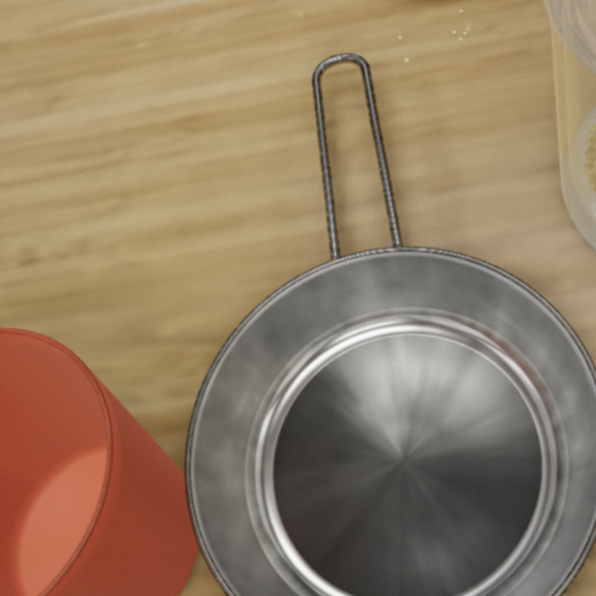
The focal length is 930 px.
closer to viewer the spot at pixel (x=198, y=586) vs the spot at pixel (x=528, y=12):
spot at pixel (x=198, y=586)
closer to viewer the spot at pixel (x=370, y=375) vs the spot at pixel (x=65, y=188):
spot at pixel (x=370, y=375)
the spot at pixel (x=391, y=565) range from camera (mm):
273
